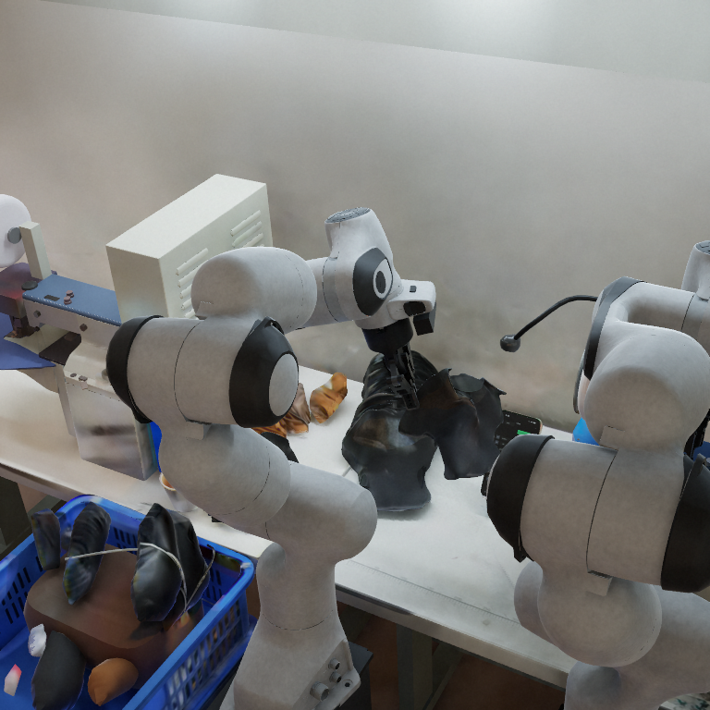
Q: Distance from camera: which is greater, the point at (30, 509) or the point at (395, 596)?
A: point at (30, 509)
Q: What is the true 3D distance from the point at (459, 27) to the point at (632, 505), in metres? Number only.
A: 1.06
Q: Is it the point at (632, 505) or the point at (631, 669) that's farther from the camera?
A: point at (631, 669)
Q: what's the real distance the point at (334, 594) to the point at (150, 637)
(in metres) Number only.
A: 0.37
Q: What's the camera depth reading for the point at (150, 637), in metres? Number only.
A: 1.67
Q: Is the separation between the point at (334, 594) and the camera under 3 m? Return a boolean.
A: True
